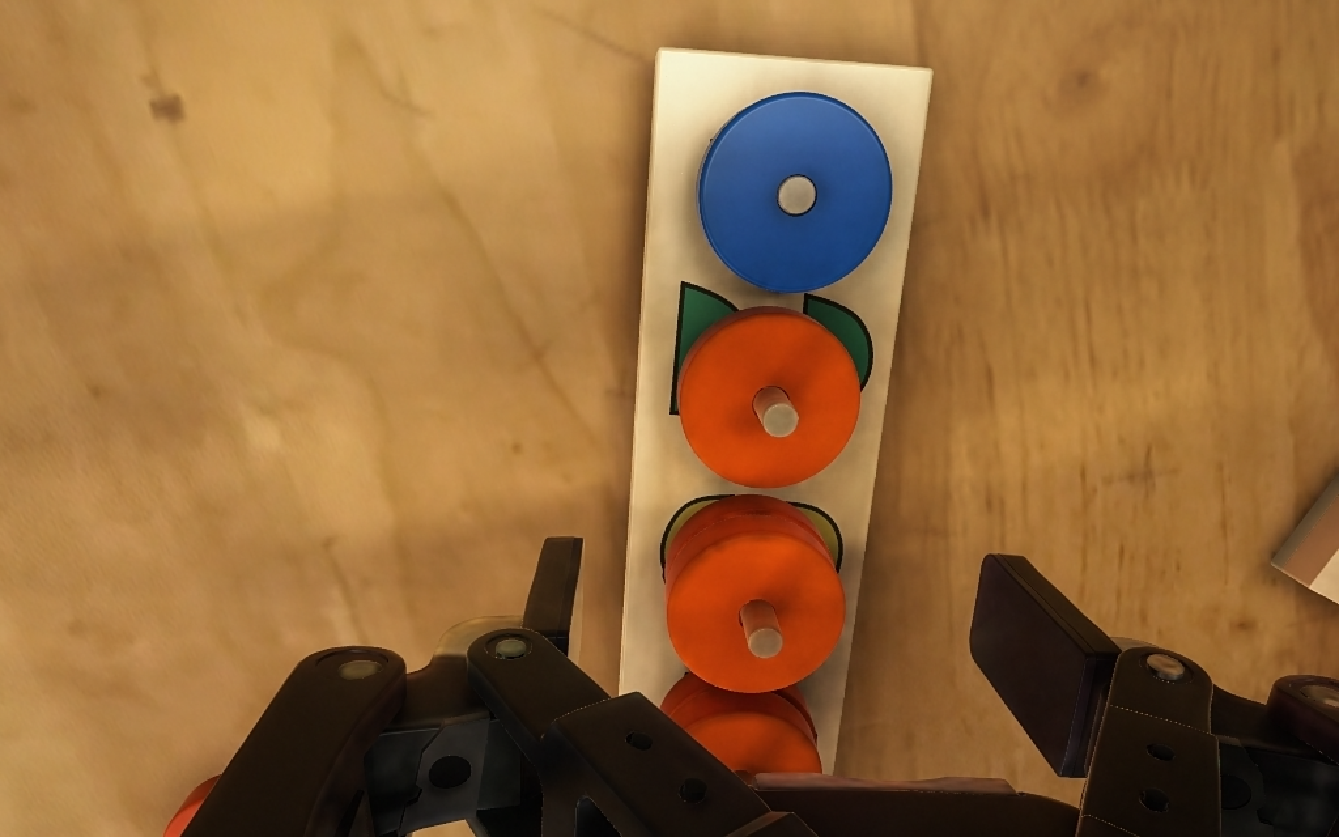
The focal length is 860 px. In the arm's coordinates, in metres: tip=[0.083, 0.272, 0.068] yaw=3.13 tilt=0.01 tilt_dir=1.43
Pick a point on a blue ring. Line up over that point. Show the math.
Blue ring: pixel (850, 157)
Going straight down, the gripper lands at: (762, 549)
Offset right in the picture ≈ 0.010 m
Offset up in the picture ≈ 0.079 m
Picture right, in the arm's axes = (cos(yaw), sin(yaw)) = (cos(3.13), sin(3.13)) = (-1.000, 0.012)
Picture up, in the arm's axes = (-sin(yaw), cos(yaw)) = (-0.012, -1.000)
Move = offset right × picture right + offset up × picture up = 0.010 × (-1.000, 0.012) + 0.079 × (-0.012, -1.000) = (-0.011, -0.079) m
Target = tip + move = (0.083, 0.272) + (-0.011, -0.079) = (0.072, 0.193) m
Distance to move = √((-0.011)² + (-0.079)²) = 0.080 m
Lined up before moving (within 0.02 m)? 0.080 ≥ 0.02, so no
